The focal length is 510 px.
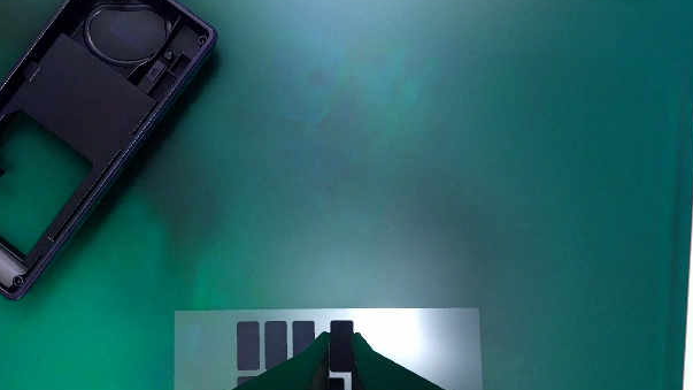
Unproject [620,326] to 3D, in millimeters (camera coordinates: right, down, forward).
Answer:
(103, 50, 192)

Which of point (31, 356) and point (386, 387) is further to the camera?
point (31, 356)

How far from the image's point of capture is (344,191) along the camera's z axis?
7.77 inches

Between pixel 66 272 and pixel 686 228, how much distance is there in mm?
239

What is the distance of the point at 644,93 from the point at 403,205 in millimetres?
103

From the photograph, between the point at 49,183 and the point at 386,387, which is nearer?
the point at 386,387

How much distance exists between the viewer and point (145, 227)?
198 mm

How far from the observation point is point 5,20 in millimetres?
204

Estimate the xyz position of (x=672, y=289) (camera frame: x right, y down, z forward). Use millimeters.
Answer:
(124, 36, 192)

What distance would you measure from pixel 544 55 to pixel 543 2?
2.1 centimetres

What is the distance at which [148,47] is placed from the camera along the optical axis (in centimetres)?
20.0

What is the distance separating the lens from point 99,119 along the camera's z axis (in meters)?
0.193

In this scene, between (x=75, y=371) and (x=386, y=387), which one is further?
(x=75, y=371)

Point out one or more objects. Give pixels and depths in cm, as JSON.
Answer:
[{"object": "black plastic housing", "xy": [108, 52], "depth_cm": 20.0}]

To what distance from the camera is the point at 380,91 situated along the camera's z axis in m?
0.199

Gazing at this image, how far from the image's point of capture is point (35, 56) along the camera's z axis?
0.638ft

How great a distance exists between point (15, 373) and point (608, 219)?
23.5 cm

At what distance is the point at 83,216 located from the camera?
188 millimetres
